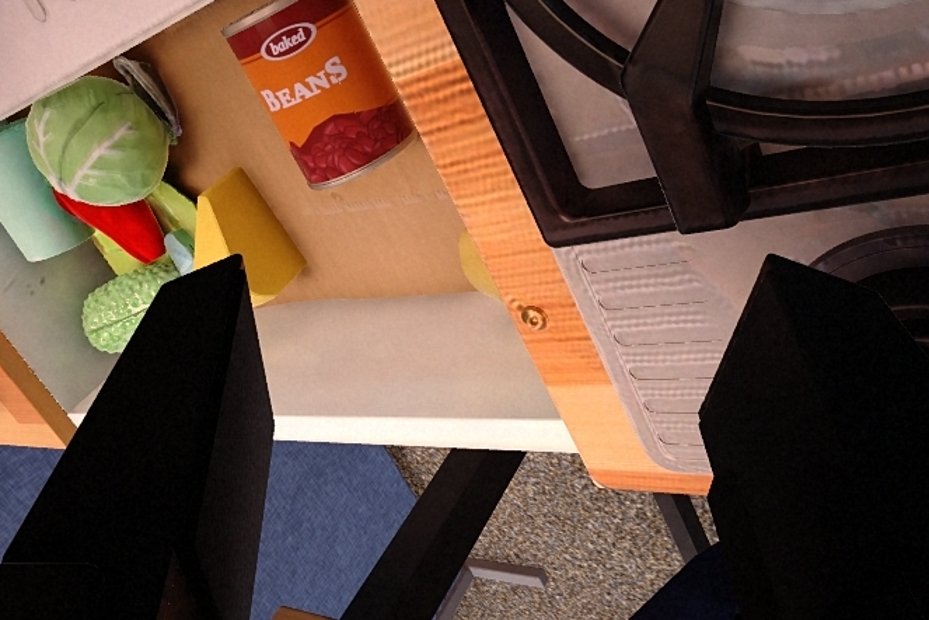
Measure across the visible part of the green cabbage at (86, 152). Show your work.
Actual span ~ 5.4 cm
Edges: (54, 186), (139, 98)
Span in pixels = sqrt((139 - 54)**2 + (186 - 98)**2) = 122 px
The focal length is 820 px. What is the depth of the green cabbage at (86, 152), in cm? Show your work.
Depth = focal length * actual span / span in pixels = 820 * 5.4 / 122 = 36.3 cm
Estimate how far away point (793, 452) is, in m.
0.08
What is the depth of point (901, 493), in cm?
6.4
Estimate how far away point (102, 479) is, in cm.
6.5
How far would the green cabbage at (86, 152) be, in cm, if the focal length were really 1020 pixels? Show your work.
Depth = focal length * actual span / span in pixels = 1020 * 5.4 / 122 = 45.1 cm
